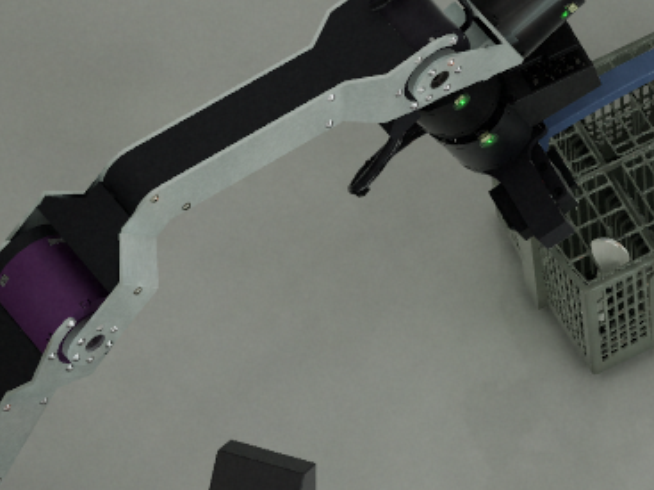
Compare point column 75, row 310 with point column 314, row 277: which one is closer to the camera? Point column 75, row 310.
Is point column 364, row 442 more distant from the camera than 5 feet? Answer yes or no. Yes.
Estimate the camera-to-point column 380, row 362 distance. 10.6 feet.
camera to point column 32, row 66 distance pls 11.1 feet.
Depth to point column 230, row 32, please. 11.1 feet.
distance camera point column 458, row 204 10.8 feet.
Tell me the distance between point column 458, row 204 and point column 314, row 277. 0.4 feet.
